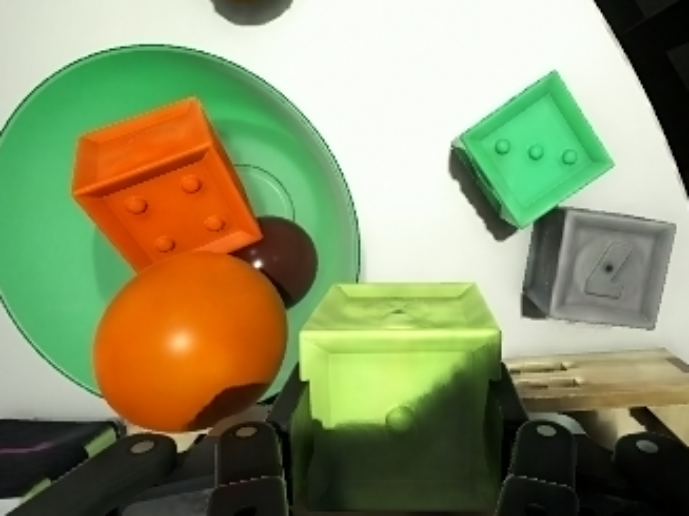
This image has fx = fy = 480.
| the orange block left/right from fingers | Left 3.5 inches. |
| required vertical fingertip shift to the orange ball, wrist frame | Up 0.6 inches. |
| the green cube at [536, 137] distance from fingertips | 5.4 inches. |
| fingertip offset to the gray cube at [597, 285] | Right 3.7 inches; up 0.4 inches; forward 3.5 inches. |
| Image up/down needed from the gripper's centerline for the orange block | Up. |
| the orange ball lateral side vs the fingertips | Left. |
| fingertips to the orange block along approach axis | 2.3 inches. |
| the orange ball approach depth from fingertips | 1.0 inches. |
